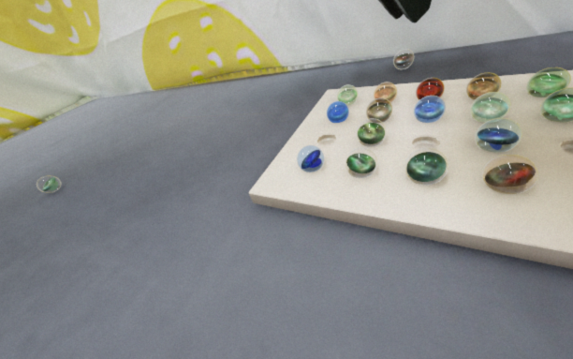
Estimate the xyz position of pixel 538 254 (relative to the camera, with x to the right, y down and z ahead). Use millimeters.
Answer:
(71, 21, 64)

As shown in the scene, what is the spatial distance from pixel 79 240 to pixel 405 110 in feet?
0.664

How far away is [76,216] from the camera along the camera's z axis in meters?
0.147

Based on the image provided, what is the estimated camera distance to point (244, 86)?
28.5 cm

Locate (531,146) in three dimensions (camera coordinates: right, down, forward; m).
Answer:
(0.096, -0.013, 0.089)

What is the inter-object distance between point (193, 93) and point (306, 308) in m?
0.337

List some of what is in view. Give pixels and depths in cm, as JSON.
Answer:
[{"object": "royal blue marble", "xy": [307, 155], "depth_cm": 10.6}, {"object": "brown red marble", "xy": [507, 171], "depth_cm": 7.3}, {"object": "dark green marble", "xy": [361, 159], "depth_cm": 9.4}, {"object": "dark blue marble", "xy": [489, 134], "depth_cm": 8.9}]

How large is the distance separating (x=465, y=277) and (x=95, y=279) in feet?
0.476

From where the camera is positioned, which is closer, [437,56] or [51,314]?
[51,314]

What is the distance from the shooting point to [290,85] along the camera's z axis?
243mm

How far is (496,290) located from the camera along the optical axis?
6.4 centimetres

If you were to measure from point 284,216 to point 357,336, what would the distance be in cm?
5.3

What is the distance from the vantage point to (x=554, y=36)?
0.580 feet

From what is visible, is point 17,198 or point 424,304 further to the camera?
point 17,198

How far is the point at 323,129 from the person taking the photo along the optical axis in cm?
13.9

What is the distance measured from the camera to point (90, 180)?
0.184m

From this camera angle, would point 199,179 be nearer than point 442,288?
No

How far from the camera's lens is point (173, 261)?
0.099 meters
